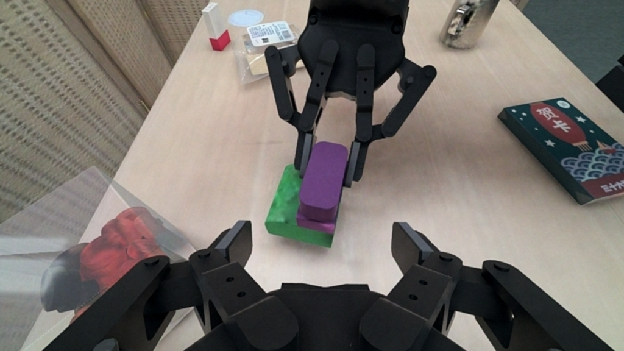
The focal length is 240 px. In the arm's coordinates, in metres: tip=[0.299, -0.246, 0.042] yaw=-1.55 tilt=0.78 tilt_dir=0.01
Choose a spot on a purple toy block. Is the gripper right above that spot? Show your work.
Purple toy block: at (325, 164)
Where the gripper would land: (319, 266)
Offset right in the image ≈ 0.003 m
Offset up in the image ≈ 0.053 m
Image right, in the arm's axes = (cos(yaw), sin(yaw)) = (cos(-1.55), sin(-1.55)) = (0.021, -1.000)
Image up, in the arm's axes = (-sin(yaw), cos(yaw)) = (1.000, 0.021)
Move = offset right * image right + offset up * image up = 0.003 * (0.021, -1.000) + 0.053 * (1.000, 0.021) = (0.053, -0.002) m
New position = tip + move = (0.299, -0.246) + (0.053, -0.002) = (0.352, -0.248) m
Length of the move = sqrt(0.053^2 + (-0.002)^2) = 0.053 m
Lined up (within 0.02 m)? 0.053 >= 0.02, so no
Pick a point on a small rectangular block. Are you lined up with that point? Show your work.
Small rectangular block: at (220, 42)
Where the gripper would land: (319, 266)
Offset right in the image ≈ -0.180 m
Offset up in the image ≈ 0.386 m
Image right, in the arm's axes = (cos(yaw), sin(yaw)) = (cos(-1.55), sin(-1.55)) = (0.021, -1.000)
Image up, in the arm's axes = (-sin(yaw), cos(yaw)) = (1.000, 0.021)
Move = offset right * image right + offset up * image up = -0.180 * (0.021, -1.000) + 0.386 * (1.000, 0.021) = (0.382, 0.188) m
New position = tip + move = (0.299, -0.246) + (0.382, 0.188) = (0.681, -0.058) m
Length of the move = sqrt(0.382^2 + 0.188^2) = 0.426 m
Lined up (within 0.02 m)? 0.426 >= 0.02, so no
